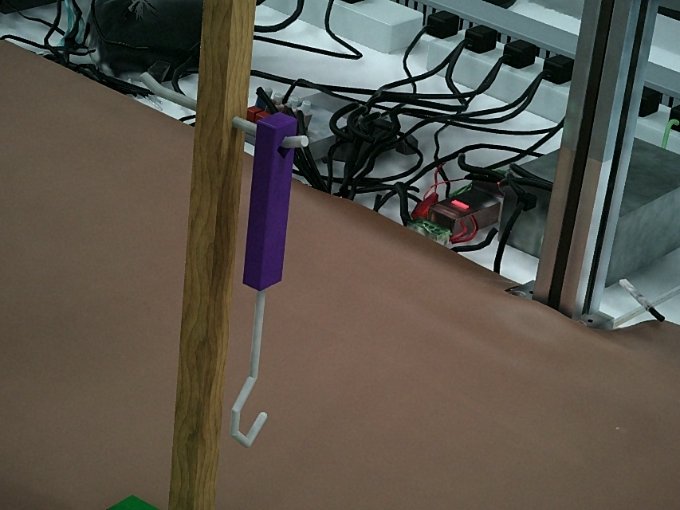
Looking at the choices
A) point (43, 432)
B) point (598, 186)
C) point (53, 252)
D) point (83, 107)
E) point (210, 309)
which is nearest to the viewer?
point (210, 309)

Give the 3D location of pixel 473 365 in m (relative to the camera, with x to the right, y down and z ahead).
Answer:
(0.100, 0.083, 1.456)

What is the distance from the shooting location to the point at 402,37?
2.07 m

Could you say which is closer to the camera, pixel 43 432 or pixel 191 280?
pixel 191 280

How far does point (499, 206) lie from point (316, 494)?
1.615 feet

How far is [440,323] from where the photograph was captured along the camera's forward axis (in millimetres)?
1510

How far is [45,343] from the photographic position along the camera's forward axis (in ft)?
4.67

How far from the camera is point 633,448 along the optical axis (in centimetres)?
137.3

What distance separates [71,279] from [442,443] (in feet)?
1.12

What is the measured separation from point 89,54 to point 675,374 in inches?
30.62

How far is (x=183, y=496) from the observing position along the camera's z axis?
116.4 centimetres

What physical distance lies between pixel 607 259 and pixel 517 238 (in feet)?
0.54

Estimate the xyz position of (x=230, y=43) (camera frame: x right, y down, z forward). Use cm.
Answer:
(-5.8, -11.2, 103.0)

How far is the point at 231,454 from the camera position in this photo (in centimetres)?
131.5

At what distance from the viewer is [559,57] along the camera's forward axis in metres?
1.94

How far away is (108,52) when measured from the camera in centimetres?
192.8

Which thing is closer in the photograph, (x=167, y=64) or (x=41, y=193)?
(x=41, y=193)
